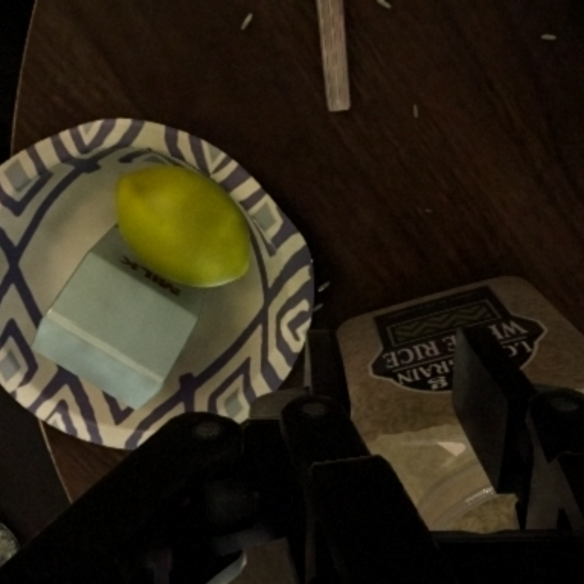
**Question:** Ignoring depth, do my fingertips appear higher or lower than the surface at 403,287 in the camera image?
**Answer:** lower

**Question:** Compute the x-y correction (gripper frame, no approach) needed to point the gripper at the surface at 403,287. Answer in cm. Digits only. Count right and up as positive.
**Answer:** (3.4, -3.9)

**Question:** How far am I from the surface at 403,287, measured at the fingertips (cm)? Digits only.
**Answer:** 17.6

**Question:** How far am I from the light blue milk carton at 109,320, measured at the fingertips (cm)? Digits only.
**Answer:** 13.9

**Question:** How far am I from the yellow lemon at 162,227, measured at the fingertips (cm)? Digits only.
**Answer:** 13.4

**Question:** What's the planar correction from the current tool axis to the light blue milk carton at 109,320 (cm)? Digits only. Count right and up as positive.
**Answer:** (-9.1, -2.8)

